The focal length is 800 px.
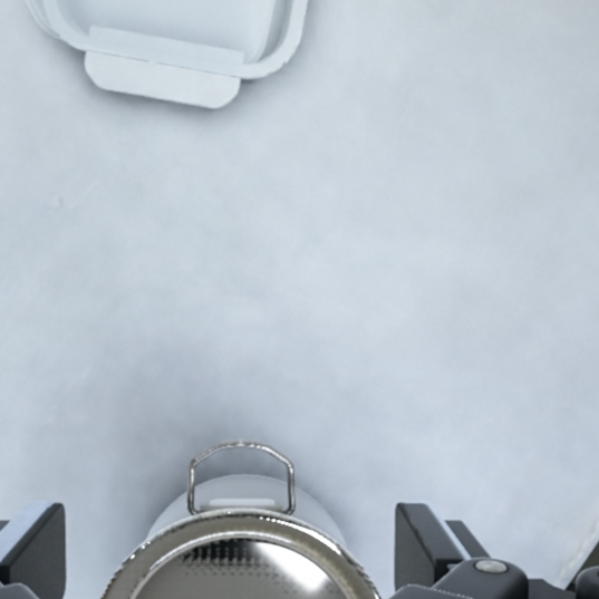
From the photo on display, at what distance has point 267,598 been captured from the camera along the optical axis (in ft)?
0.822

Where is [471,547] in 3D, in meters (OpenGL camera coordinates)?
(0.033, -0.048, -0.155)

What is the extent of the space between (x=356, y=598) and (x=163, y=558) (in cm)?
6.2

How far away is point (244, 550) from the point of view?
0.821 ft

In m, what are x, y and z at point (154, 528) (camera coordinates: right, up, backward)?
(-0.054, -0.086, -0.295)

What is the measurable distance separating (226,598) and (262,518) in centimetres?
2.9

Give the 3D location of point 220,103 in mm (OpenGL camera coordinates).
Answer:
(-29, 72, -293)

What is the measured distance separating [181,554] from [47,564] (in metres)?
0.094

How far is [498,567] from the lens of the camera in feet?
0.432

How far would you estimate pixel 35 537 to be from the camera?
15.2cm

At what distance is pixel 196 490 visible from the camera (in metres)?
0.302

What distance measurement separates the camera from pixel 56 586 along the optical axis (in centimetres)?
16.7

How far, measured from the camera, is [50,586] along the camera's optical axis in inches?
6.41

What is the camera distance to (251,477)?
30.6 cm

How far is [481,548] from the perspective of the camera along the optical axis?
6.10 inches
